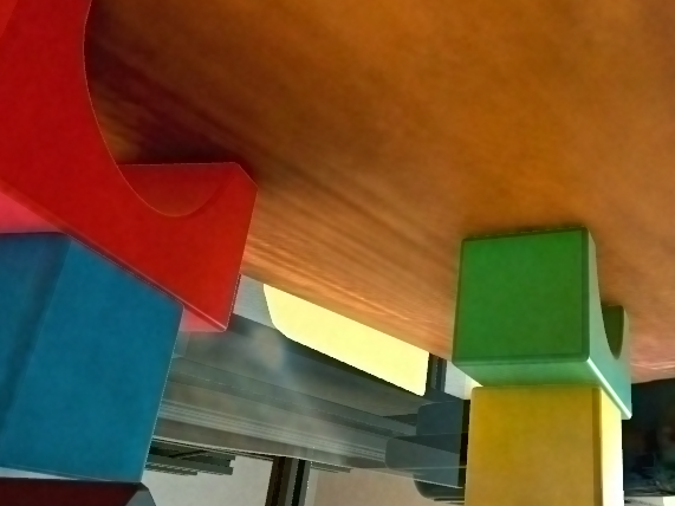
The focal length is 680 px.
Which of the yellow cube located at (542, 439) and the spot at (607, 144) is the camera farther from?
Answer:
The yellow cube located at (542, 439)
What's the distance from my viewpoint to the green arch located at (552, 306)?
Answer:
135 millimetres
Quick one: the spot at (359, 180) nearer the lens than the spot at (71, 333)?
Answer:
No
Is the spot at (312, 182) nearer to the camera than the spot at (382, 300), or the other way round?
Answer:
The spot at (312, 182)
